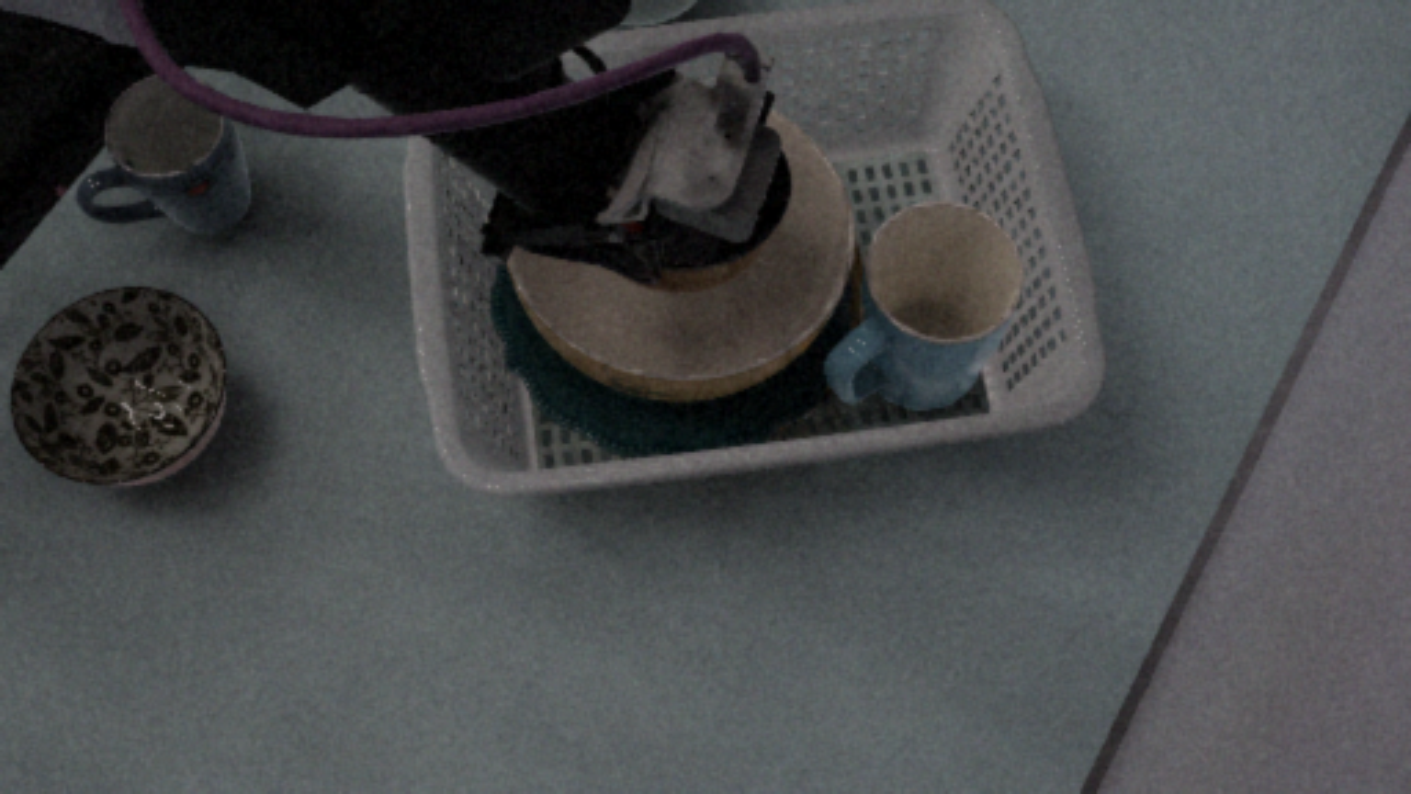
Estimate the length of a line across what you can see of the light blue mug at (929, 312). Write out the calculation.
Real size ≈ 7.8 cm
Edge pixels: (860, 286), (1000, 339)
Apparent size = √((1000 − 860)² + (339 − 286)²) = 150 px
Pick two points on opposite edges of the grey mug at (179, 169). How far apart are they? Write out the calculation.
Real size ≈ 9.6 cm
Edge pixels: (104, 138), (250, 199)
Apparent size = √((250 − 104)² + (199 − 138)²) = 158 px
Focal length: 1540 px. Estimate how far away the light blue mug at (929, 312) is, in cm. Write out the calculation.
Depth = focal length × real size / apparent size = 1540 × 7.8 / 150 = 80.1 cm
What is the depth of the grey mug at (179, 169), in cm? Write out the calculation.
Depth = focal length × real size / apparent size = 1540 × 9.6 / 158 = 93.6 cm
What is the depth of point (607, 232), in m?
0.635
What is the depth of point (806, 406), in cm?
85.3
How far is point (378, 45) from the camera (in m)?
0.591
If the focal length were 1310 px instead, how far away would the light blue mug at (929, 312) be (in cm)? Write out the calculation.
Depth = focal length × real size / apparent size = 1310 × 7.8 / 150 = 68.1 cm
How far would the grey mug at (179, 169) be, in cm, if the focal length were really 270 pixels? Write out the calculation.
Depth = focal length × real size / apparent size = 270 × 9.6 / 158 = 16.4 cm
